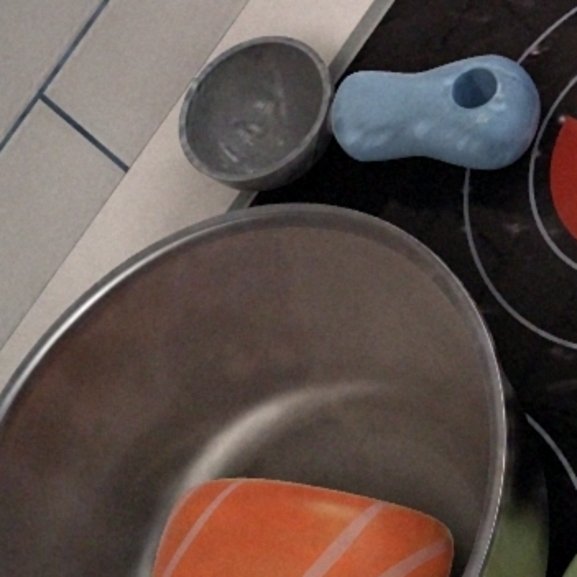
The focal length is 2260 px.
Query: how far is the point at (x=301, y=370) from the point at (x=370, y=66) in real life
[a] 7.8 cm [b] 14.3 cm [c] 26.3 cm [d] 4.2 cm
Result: a
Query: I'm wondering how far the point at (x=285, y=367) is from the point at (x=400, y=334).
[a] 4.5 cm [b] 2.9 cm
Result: b
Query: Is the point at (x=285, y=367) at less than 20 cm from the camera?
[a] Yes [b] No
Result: b
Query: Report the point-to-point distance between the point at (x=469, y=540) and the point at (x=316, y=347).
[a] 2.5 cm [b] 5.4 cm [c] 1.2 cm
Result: b
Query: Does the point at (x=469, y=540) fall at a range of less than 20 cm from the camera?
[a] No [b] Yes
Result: a
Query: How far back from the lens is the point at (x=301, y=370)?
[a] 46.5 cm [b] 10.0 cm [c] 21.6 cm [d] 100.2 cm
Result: a
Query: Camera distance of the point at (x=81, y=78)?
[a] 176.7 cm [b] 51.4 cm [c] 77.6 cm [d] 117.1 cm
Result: b
